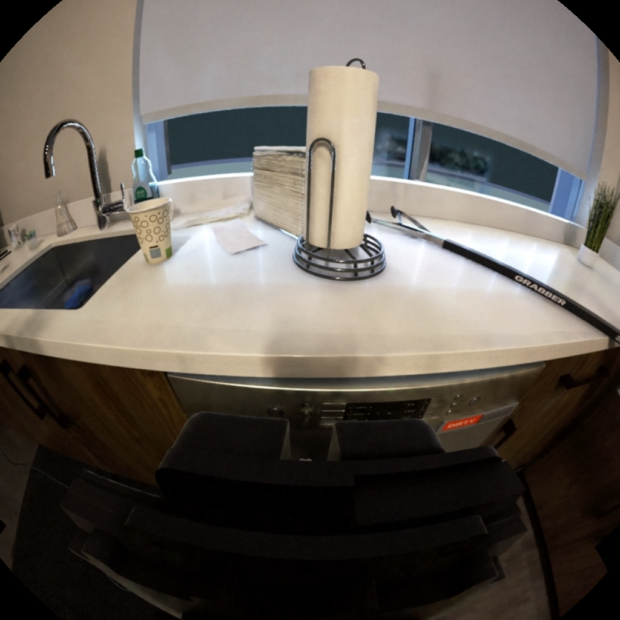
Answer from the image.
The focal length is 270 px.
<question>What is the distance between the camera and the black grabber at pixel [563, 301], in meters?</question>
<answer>0.383 meters</answer>
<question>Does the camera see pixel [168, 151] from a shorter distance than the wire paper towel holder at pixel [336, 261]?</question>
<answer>Nope</answer>
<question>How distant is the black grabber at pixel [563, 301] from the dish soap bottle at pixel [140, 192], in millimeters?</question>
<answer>1098 millimeters</answer>
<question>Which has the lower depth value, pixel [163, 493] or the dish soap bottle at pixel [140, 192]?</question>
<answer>Pixel [163, 493]</answer>
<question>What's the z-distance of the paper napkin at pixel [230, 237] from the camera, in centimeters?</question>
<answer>56.5 centimeters</answer>
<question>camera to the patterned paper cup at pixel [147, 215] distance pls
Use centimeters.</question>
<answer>40.1 centimeters</answer>
